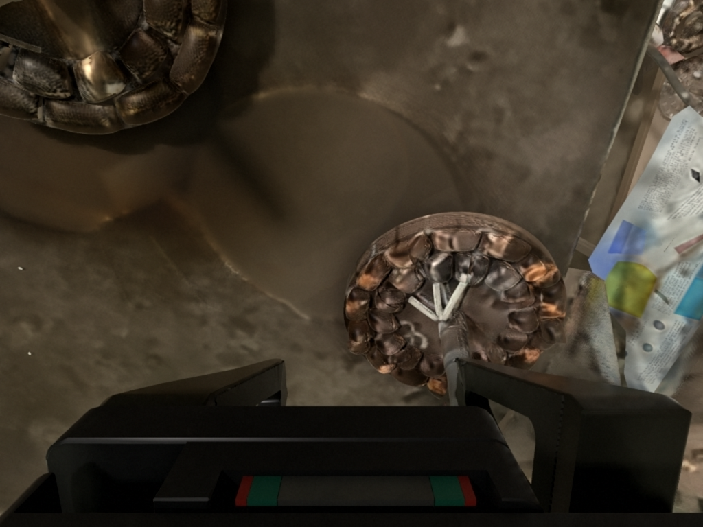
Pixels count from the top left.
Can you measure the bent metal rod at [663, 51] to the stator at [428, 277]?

30.3 inches

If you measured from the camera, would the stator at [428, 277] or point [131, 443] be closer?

Point [131, 443]

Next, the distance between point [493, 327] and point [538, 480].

8.2 inches

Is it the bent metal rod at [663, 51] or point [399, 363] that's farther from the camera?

The bent metal rod at [663, 51]

